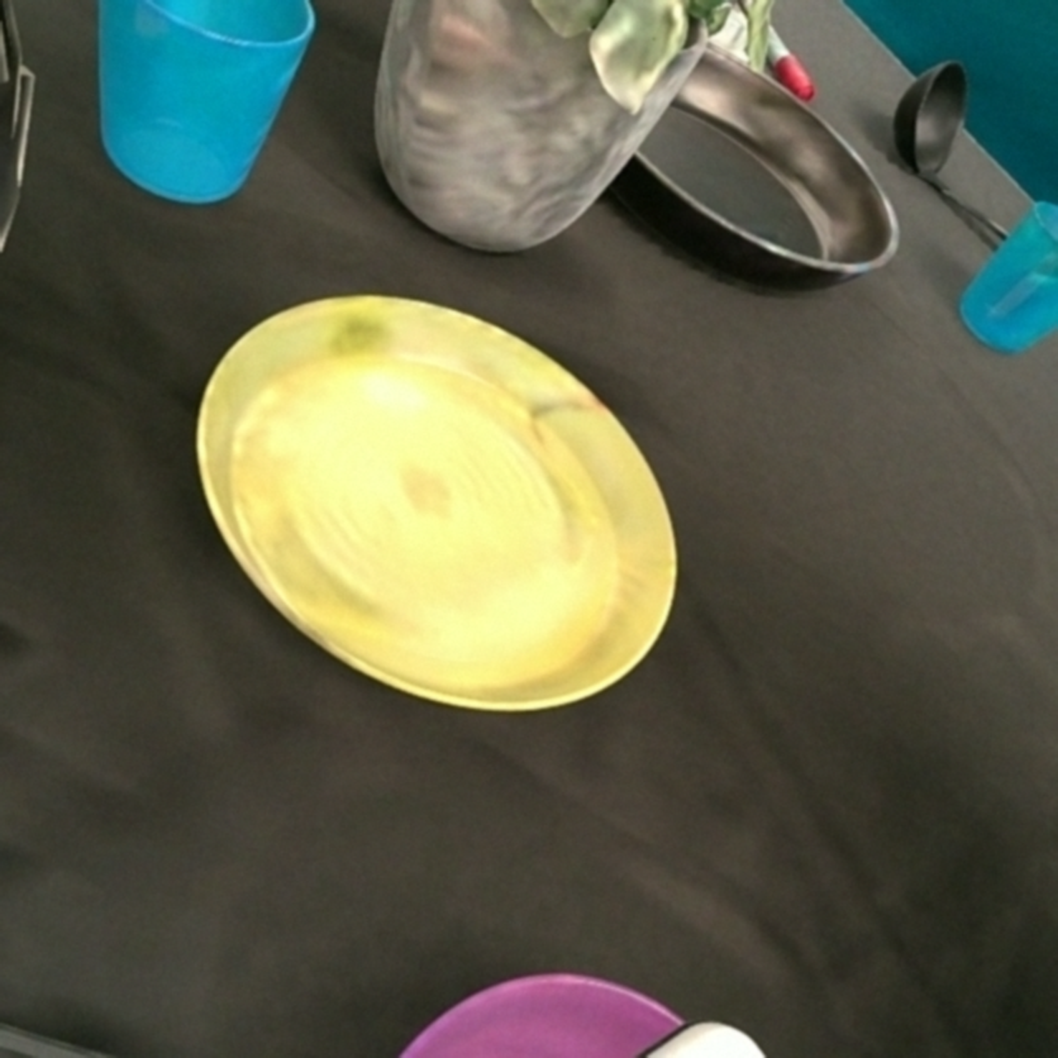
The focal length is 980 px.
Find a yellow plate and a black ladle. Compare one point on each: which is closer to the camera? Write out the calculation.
Yellow plate: at (395, 559), depth ~ 34.4 cm
Black ladle: at (938, 109), depth ~ 84.7 cm
Compare the depths: 34.4 < 84.7
Closer to the camera: yellow plate
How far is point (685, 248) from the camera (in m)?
0.558
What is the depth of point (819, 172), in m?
0.688
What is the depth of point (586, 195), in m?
0.455
